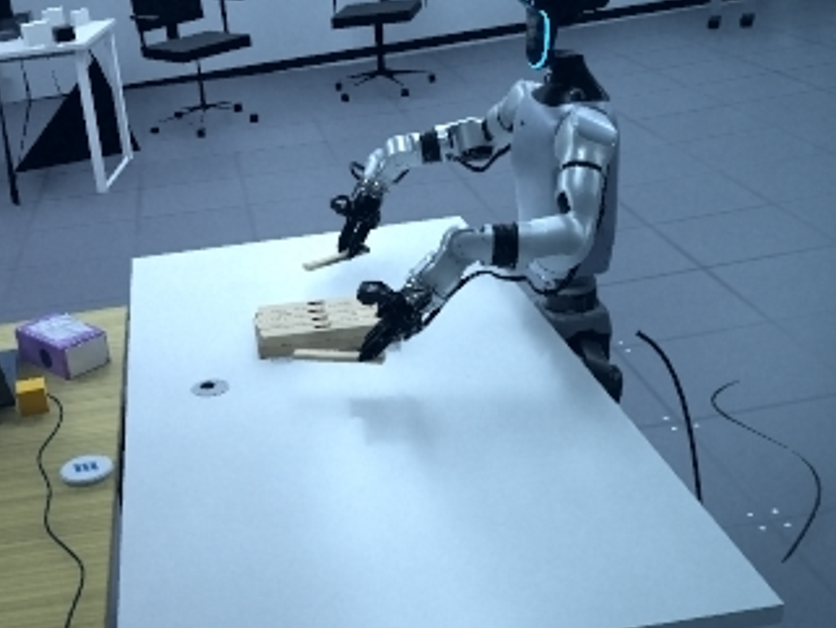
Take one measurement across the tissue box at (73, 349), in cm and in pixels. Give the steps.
Real span ≈ 17.0 cm
Opposite edges: (16, 329), (109, 363)
Span in the image = √((109 − 16)² + (363 − 329)²) = 99 px
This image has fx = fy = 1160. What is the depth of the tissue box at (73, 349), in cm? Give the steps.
Distance = focal length × real span ÷ span in the image = 1160 × 17.0 ÷ 99 = 199.2 cm
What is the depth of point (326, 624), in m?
1.254
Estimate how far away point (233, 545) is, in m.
1.409
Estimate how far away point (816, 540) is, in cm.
257.2
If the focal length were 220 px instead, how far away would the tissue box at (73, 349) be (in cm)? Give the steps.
Distance = focal length × real span ÷ span in the image = 220 × 17.0 ÷ 99 = 37.8 cm
